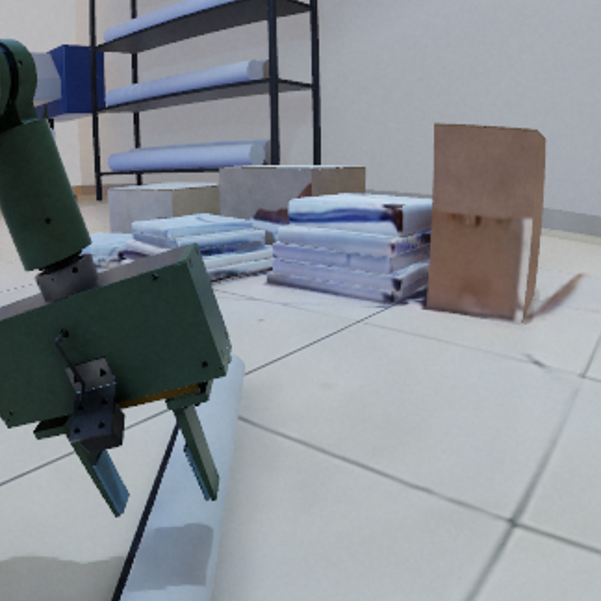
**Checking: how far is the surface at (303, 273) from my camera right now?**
115.0 centimetres

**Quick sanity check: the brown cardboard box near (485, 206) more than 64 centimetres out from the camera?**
yes

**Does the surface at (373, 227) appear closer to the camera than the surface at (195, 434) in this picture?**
no

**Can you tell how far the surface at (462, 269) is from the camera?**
99.5 centimetres

